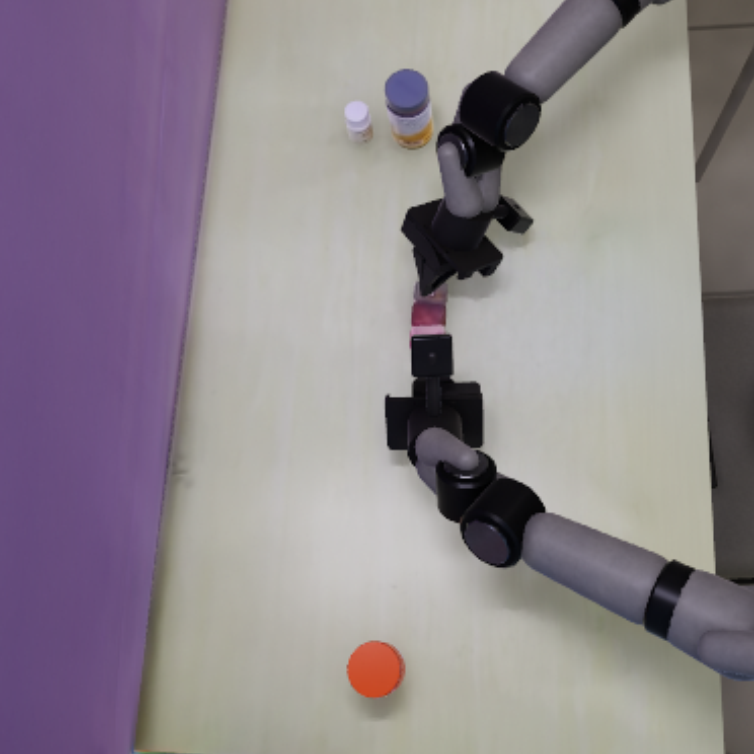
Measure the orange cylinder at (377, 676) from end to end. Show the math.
Physical size: about 5.2 cm
Opposite edges: (361, 644), (386, 694)
Size in the image = sqrt((386 - 361)^2 + (694 - 644)^2) = 56 px
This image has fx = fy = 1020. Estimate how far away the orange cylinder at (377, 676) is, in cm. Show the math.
Distance from the camera = focal length * physical size / size in the image = 1020 * 5.2 / 56 = 94.7 cm
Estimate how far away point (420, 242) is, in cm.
111.3
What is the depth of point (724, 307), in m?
1.752
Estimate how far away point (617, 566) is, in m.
0.852
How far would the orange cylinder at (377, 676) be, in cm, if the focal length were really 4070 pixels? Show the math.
Distance from the camera = focal length * physical size / size in the image = 4070 * 5.2 / 56 = 377.9 cm
